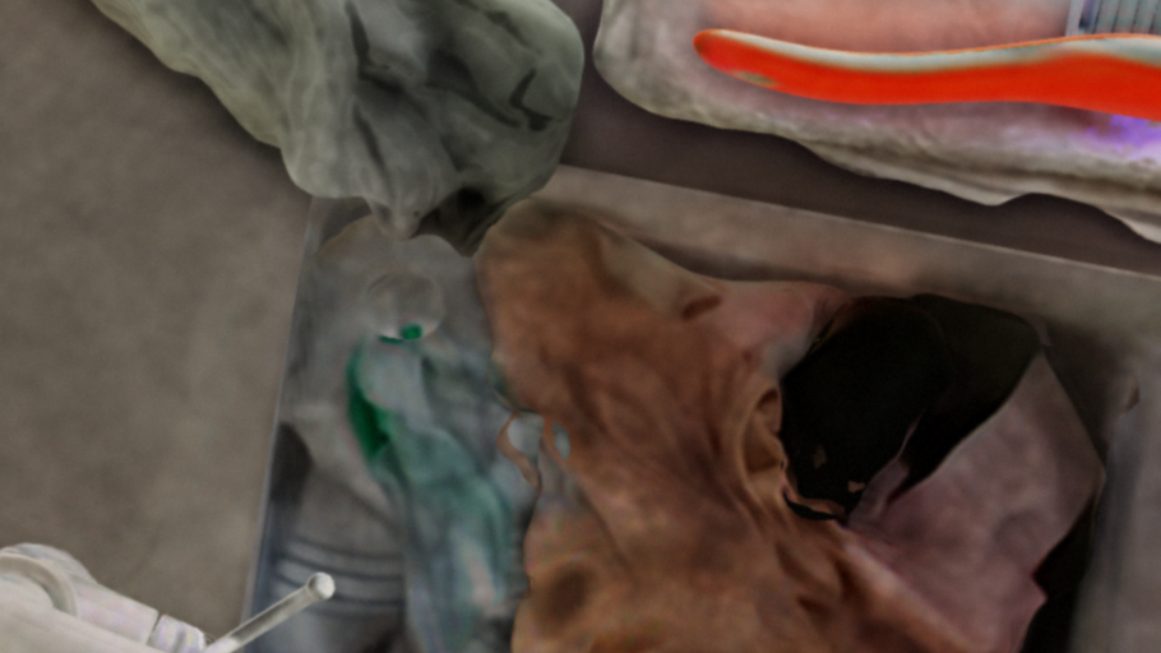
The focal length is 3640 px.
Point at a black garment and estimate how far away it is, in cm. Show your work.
Location: (857, 401)
Edges: (796, 478), (924, 307)
Size in pixels = √((924 - 796)² + (478 - 307)²) = 214 px
Actual size ≈ 7.9 cm
Distance = focal length × actual size / size in pixels = 3640 × 7.9 / 214 = 134.4 cm
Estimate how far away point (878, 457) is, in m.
1.311
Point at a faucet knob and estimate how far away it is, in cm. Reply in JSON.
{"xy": [193, 651], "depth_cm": 114.2}
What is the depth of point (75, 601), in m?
1.123
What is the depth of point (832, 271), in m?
1.356
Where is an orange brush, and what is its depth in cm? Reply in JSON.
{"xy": [1116, 51], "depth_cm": 118.5}
